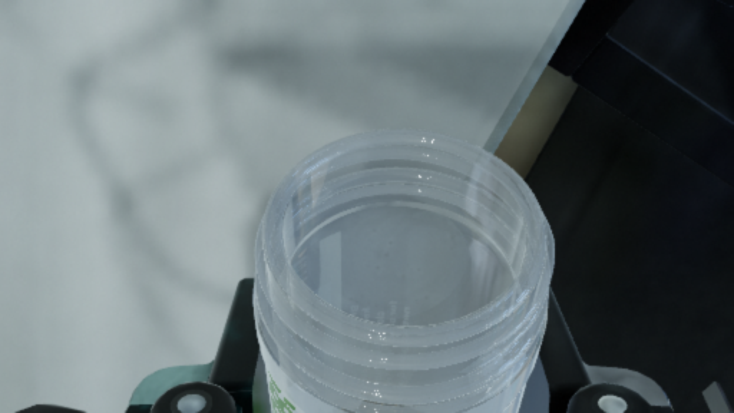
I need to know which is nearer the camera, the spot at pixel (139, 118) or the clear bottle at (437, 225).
The clear bottle at (437, 225).
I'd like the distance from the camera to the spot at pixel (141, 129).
Approx. 23.5cm.
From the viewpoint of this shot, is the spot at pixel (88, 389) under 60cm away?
Yes.
